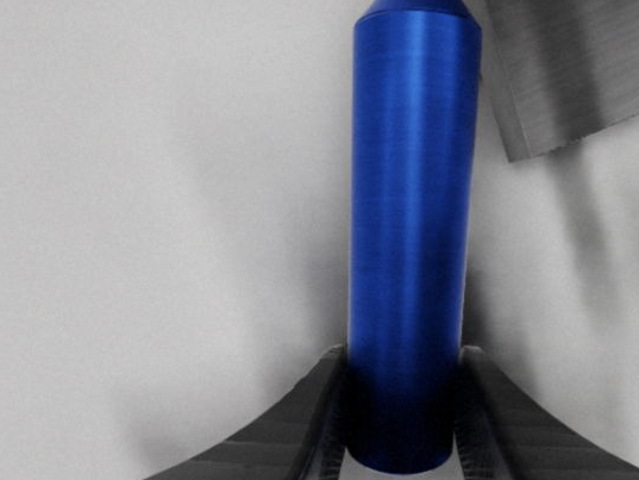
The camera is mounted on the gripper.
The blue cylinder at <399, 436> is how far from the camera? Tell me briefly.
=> Looks like 9 cm.
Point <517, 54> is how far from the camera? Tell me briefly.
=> Looks like 10 cm.
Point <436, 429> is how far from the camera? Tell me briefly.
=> Looks like 9 cm.
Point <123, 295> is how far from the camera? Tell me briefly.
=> Looks like 12 cm.
